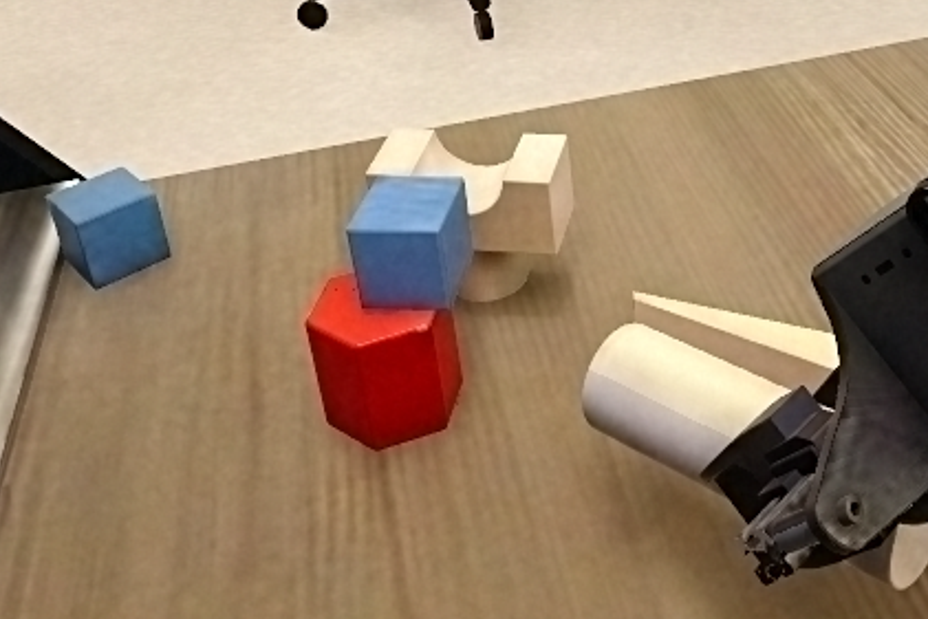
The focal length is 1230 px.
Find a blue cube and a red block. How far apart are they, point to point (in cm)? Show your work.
Blue cube: pixel (91, 227), depth ≈ 44.2 cm
Red block: pixel (417, 360), depth ≈ 36.2 cm
Gap across the image ≈ 13.5 cm
Depth gap = 44.2 - 36.2 = 8.0 cm
Straight-line distance = sqrt(gap across the image^2 + depth gap^2) = sqrt(13.5^2 + 8.0^2) = 15.7 cm
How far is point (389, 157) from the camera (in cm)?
40.7
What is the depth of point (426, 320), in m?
0.36
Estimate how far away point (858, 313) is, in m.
0.24
